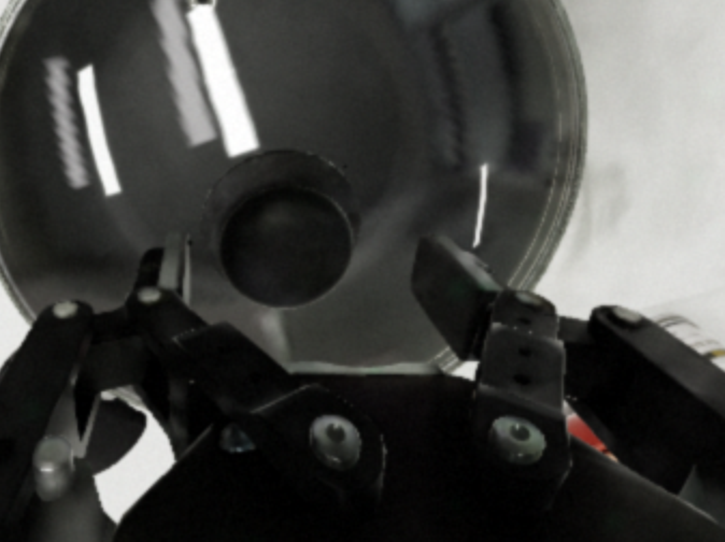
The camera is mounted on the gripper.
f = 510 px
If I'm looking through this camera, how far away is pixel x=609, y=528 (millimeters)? 83 millimeters.
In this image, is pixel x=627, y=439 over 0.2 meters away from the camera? No.
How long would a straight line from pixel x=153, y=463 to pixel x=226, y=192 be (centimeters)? 32.6 centimeters.
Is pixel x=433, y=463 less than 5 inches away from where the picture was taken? Yes.
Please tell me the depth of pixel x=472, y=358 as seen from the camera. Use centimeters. 14.8 centimeters.
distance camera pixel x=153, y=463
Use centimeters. 40.1 centimeters.
